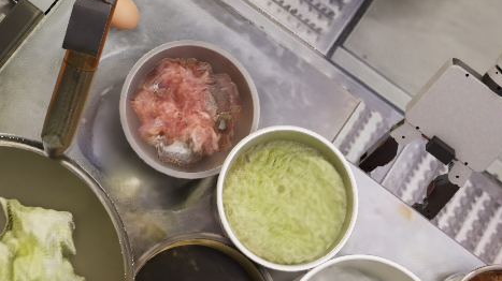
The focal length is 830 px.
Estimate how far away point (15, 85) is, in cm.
104.3
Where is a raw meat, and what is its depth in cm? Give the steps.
Location: (187, 116)
Opposite edges: (131, 97), (234, 124)
Apparent span = √((234 − 131)² + (124 − 97)²) = 106 px
Physical span ≈ 13.3 cm
Depth = focal length × physical span / apparent span = 830 × 13.3 / 106 = 104.1 cm
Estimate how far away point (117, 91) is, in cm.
105.2
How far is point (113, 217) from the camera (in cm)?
85.3
